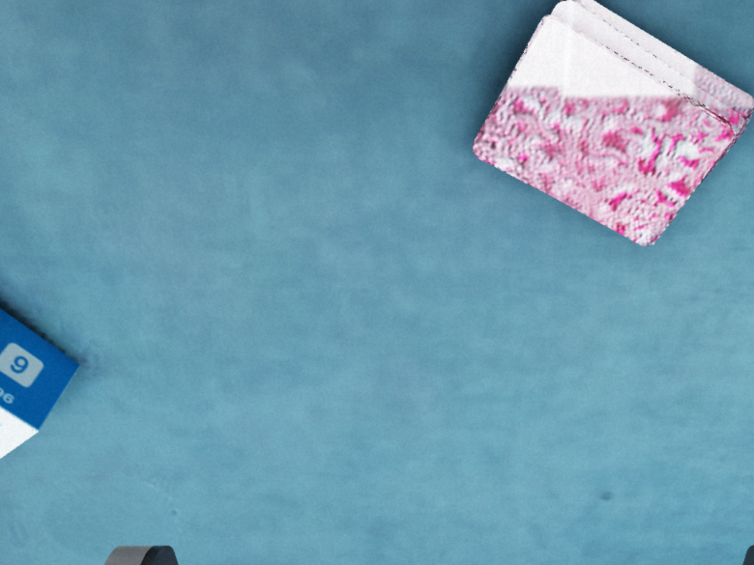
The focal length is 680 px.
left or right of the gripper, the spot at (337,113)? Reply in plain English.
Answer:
To line up with the spot at (337,113), the gripper must shift left.
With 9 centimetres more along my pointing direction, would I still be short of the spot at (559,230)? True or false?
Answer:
true
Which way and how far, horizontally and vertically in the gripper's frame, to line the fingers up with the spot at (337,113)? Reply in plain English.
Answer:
The sideways and vertical offset from the gripper's axis to the spot at (337,113) is 5 centimetres to the left and 2 centimetres up.
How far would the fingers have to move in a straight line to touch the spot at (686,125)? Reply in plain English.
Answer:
The gap from the gripper tips to the spot at (686,125) is around 21 centimetres.
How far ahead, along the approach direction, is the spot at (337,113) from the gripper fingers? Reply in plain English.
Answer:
Moving straight along its axis, the tool tip reaches the level of the spot at (337,113) after 21 centimetres.
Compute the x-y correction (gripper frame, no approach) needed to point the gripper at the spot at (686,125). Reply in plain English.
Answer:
Aligning the claw with the spot at (686,125) in the gripper frame takes 9 centimetres to the right and 2 centimetres up.
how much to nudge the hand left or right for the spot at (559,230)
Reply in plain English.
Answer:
Lining my fingers up with the spot at (559,230) takes a sideways move of 4 centimetres to the right.
